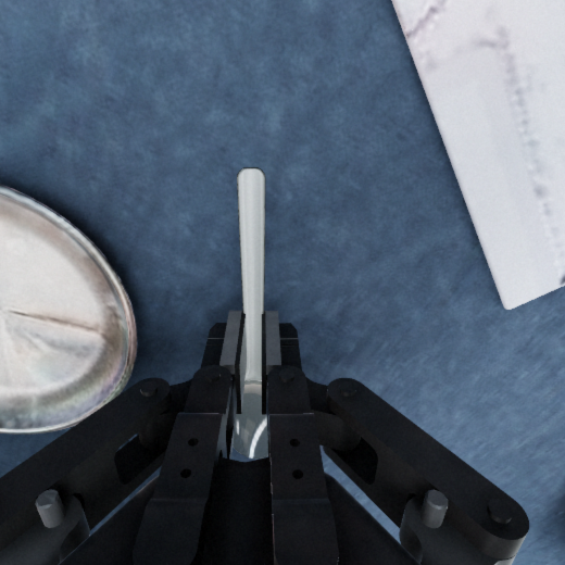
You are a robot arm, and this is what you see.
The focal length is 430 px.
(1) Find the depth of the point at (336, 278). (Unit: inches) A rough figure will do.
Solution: 8 in
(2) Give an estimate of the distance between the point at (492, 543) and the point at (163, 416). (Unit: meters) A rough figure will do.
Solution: 0.09 m
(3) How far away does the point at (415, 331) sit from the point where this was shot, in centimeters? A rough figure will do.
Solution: 22 cm
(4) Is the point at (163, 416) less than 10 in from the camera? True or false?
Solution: True
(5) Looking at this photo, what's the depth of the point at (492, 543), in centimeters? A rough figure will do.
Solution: 9 cm
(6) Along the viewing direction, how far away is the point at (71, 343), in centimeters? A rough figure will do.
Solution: 22 cm
